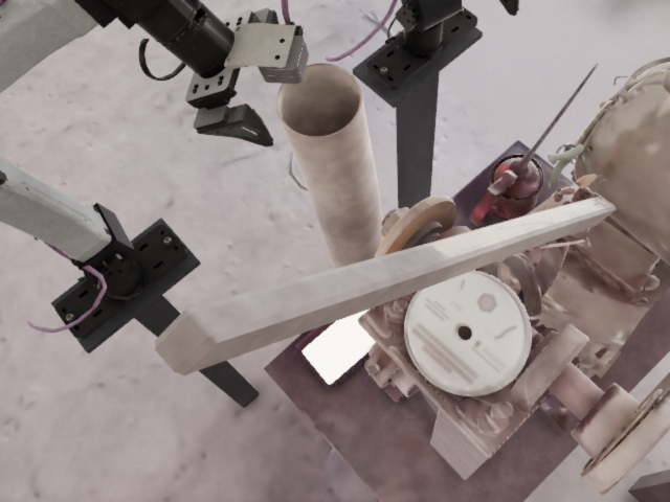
Along the viewing direction, how far away is the white disc at x=484, y=352, in cm? A rough figure will do.
=> Depth: 60cm.
Please identify which of point x=266, y=315 and the machine wheel assembly at x=597, y=420 is nearest the camera.
=> Point x=266, y=315 is closer.
What is the depth value of the red oil can at x=518, y=180, in cm? A rough figure will do.
=> 91cm from the camera.
Depth of point x=491, y=306 minus depth of point x=285, y=318, in cm? A rough figure will do.
=> 30cm.
Point x=331, y=398 vs the long straight bar at x=202, y=332: is the first one farther from the camera? Yes or no?
=> yes
What distance separates point x=397, y=488 from the camera, in cm? A rough figure will do.
=> I'd estimate 88cm.
